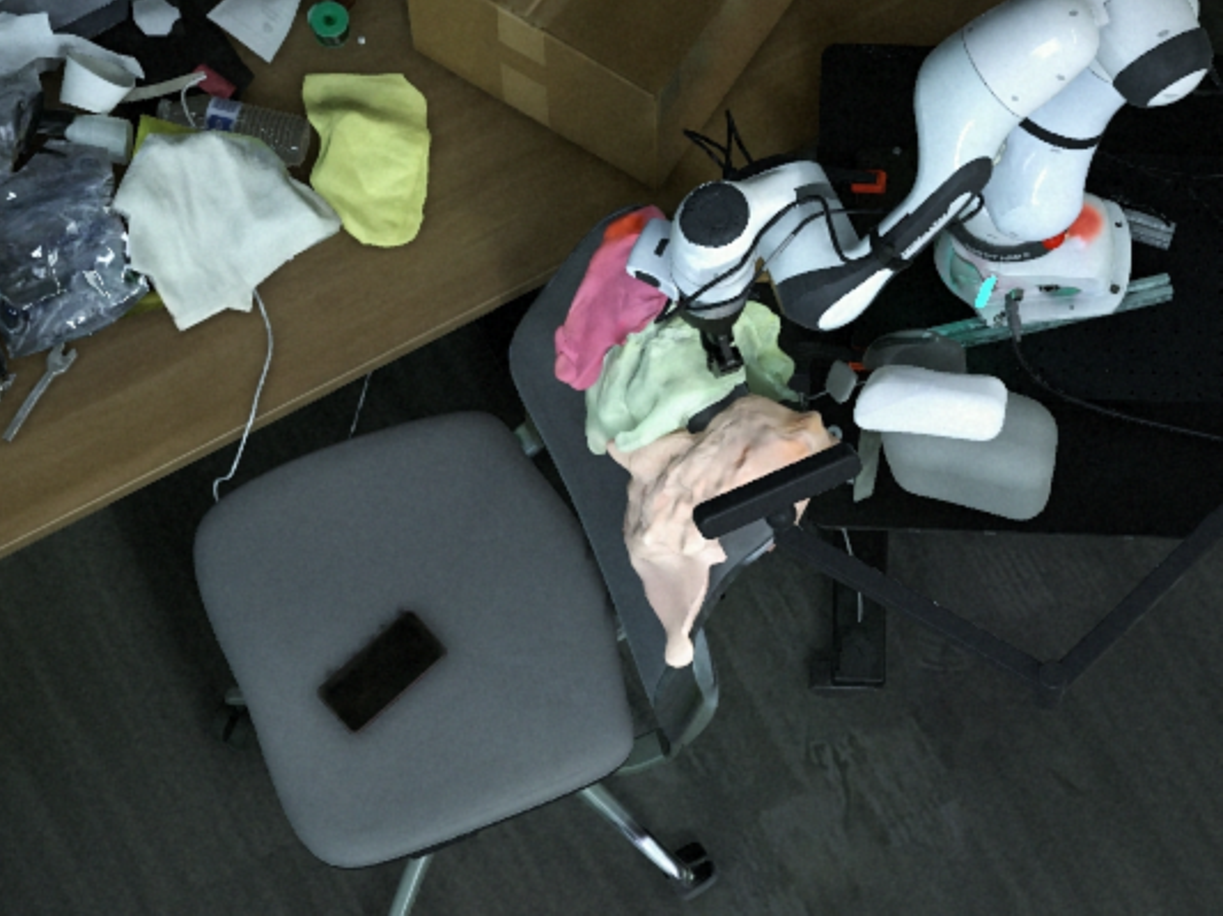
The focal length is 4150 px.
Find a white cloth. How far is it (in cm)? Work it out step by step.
Location: (187, 203)
Edge pixels: (142, 142), (263, 277)
Apparent size = sqrt((263 - 142)^2 + (277 - 142)^2) = 181 px
Actual size: about 21.4 cm
Distance from the camera = focal length * actual size / apparent size = 4150 * 21.4 / 181 = 490.7 cm
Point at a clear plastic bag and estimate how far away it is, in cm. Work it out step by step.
Location: (56, 205)
Edge pixels: (25, 167), (84, 337)
Apparent size = sqrt((84 - 25)^2 + (337 - 167)^2) = 180 px
Actual size: about 21.2 cm
Distance from the camera = focal length * actual size / apparent size = 4150 * 21.2 / 180 = 488.8 cm
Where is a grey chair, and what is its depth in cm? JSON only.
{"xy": [306, 559], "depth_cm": 497.1}
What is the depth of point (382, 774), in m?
4.872
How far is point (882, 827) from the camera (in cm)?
539.2
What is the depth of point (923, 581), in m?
5.504
